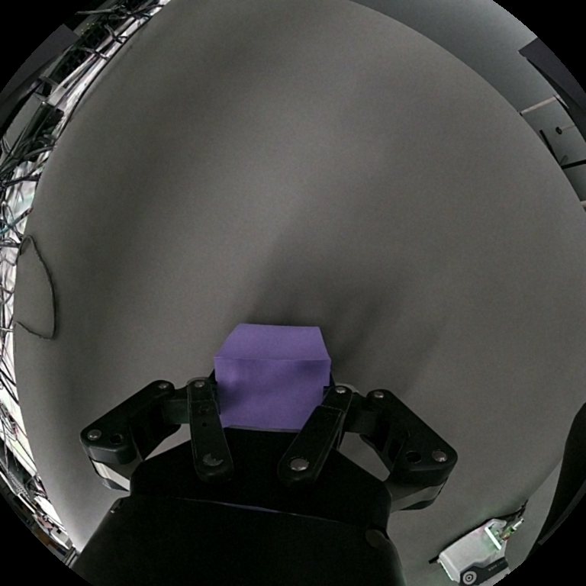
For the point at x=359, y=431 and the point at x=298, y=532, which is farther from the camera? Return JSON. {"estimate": "point at x=359, y=431"}
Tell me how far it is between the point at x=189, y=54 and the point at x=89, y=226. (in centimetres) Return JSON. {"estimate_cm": 20.6}
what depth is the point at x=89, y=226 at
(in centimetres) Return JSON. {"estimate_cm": 17.5}
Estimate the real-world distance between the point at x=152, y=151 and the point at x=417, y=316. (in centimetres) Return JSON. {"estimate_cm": 27.2}
